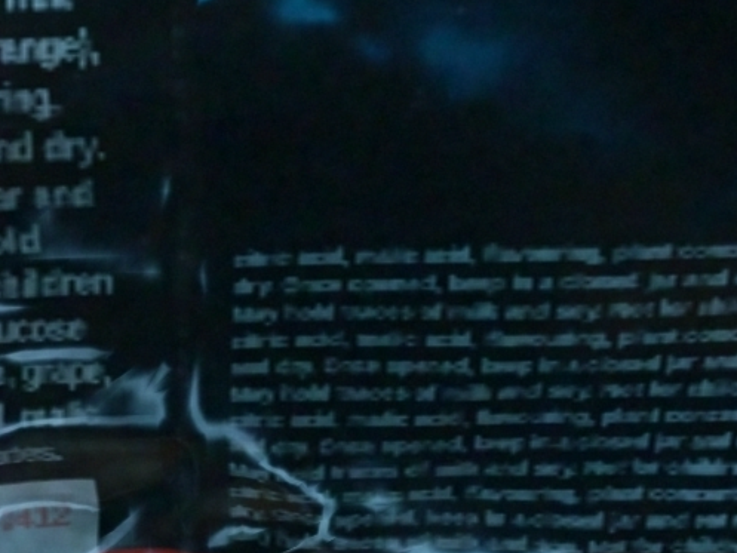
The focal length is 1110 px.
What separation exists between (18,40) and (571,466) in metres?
0.050

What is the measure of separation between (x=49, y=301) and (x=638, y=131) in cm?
4.4

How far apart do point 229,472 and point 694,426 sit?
0.035m

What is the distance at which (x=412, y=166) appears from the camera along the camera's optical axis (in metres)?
0.079

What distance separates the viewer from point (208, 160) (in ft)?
0.257

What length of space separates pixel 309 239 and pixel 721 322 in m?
0.030

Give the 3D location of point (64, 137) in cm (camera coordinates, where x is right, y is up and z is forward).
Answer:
(-2.1, 1.0, 7.9)

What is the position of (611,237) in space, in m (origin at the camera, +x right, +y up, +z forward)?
(0.017, 0.003, 0.079)

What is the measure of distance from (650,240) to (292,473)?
1.24 inches

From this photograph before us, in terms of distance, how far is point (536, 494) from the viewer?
3.31 inches

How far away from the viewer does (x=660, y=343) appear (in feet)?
0.261

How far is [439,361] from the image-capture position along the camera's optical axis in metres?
0.081

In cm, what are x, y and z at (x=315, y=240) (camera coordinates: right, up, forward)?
(-0.4, 0.3, 8.0)

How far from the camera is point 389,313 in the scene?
0.081m

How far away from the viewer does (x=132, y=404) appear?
3.32 inches

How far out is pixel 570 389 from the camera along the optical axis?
0.267ft

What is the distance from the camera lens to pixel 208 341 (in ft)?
0.268
